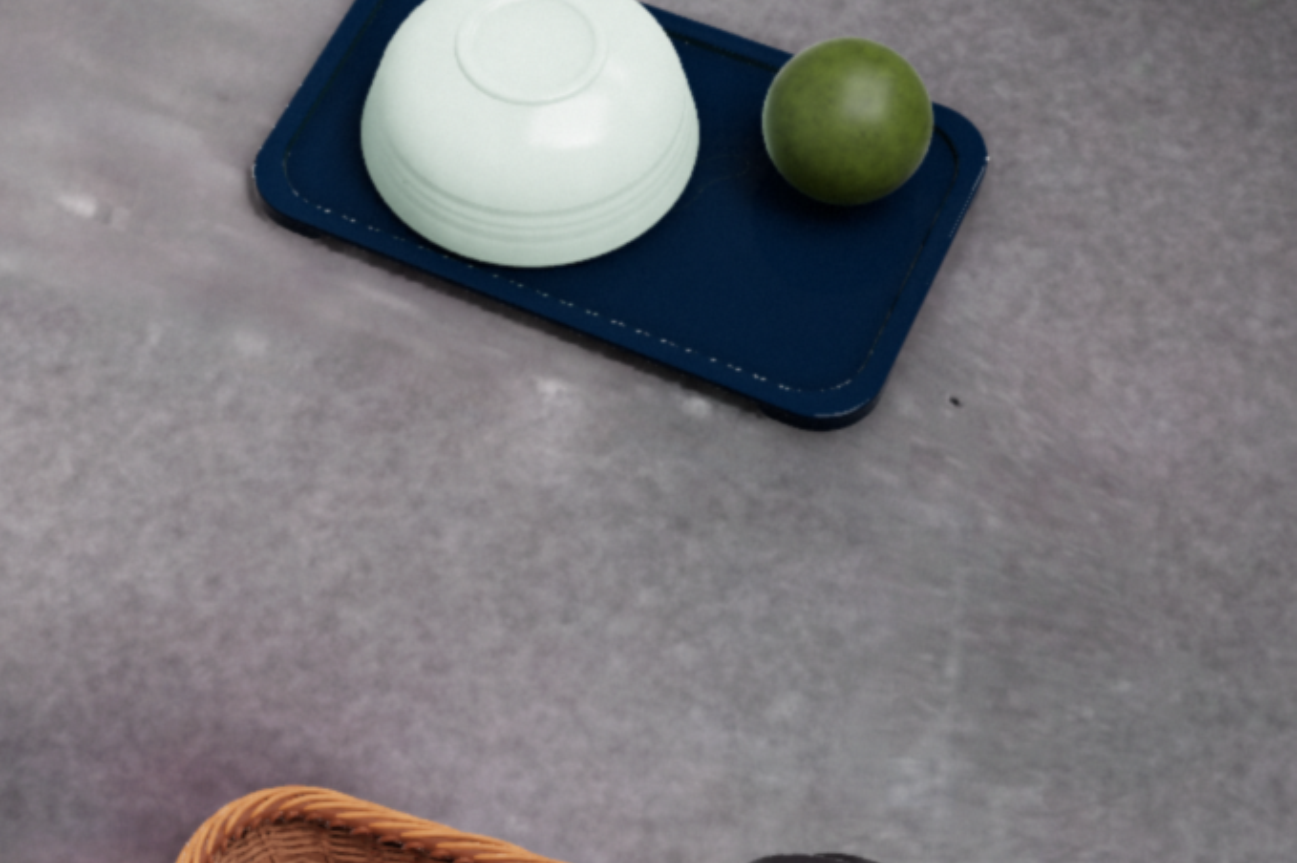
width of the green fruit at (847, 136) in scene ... 0.07 metres
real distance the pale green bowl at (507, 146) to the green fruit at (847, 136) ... 0.13 metres
